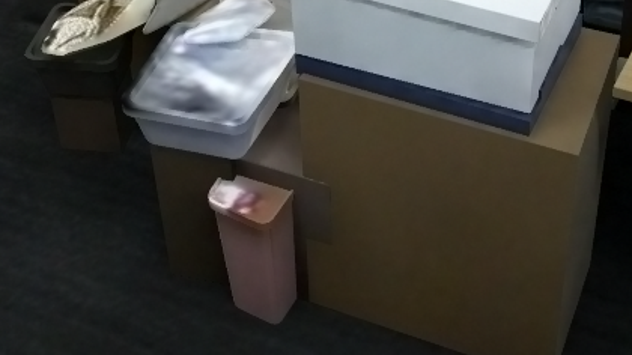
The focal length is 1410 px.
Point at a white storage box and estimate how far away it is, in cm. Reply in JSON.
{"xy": [446, 77], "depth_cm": 264.6}
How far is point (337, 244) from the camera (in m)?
3.068
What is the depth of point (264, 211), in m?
2.998
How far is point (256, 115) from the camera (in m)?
2.968
